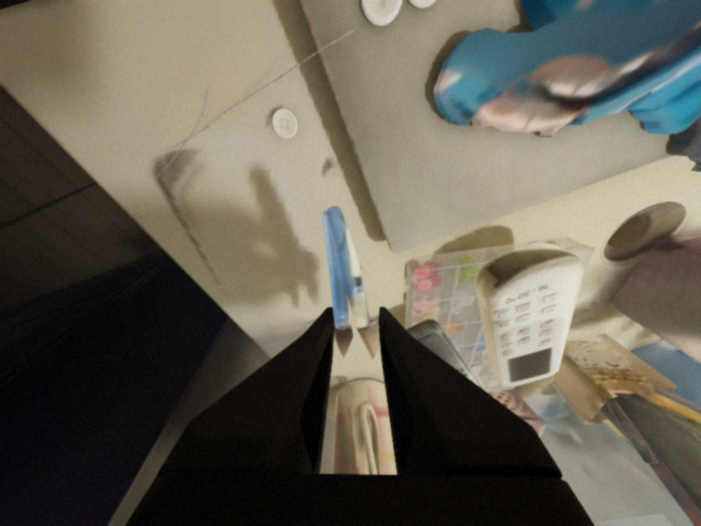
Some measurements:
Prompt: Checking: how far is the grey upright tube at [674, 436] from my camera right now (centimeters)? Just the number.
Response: 16.7

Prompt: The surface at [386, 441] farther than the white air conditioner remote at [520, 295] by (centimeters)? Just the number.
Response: 7.1

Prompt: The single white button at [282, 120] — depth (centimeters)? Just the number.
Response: 11.1

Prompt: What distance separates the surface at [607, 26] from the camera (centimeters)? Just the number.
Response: 7.5

